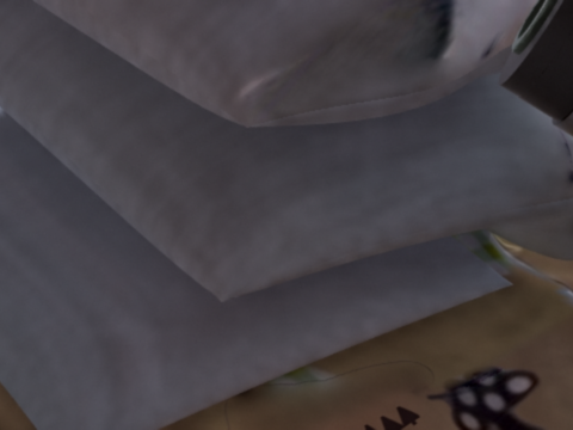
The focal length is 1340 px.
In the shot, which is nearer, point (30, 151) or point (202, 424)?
point (202, 424)

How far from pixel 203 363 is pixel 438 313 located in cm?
27.1

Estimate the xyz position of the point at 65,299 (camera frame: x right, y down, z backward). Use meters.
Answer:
(-0.171, 0.065, -1.035)

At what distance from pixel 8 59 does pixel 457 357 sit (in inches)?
17.93

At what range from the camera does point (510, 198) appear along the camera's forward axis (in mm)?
1064

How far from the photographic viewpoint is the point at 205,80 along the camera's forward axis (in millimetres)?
845

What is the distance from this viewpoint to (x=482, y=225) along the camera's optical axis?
1.064 m

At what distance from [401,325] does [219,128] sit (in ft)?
0.804

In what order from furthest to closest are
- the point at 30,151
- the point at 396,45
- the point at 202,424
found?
the point at 30,151, the point at 202,424, the point at 396,45

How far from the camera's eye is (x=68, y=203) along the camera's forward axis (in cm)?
113.5

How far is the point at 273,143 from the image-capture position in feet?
3.283

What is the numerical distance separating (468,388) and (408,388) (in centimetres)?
5.5

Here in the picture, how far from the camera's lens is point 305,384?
43.11 inches

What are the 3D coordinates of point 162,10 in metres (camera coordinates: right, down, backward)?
(-0.081, -0.134, -0.879)

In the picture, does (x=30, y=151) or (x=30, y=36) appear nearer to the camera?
(x=30, y=36)

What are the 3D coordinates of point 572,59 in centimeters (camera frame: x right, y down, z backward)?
(11.3, -6.2, -53.1)

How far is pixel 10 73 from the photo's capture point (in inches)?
43.73

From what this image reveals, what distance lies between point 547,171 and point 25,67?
435 millimetres

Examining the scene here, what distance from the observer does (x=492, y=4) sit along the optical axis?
878 millimetres

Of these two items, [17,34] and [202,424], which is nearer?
[202,424]

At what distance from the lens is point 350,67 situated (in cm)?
84.6

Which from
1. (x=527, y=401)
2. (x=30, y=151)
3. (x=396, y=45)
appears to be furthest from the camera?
(x=30, y=151)

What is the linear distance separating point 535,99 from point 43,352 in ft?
1.794
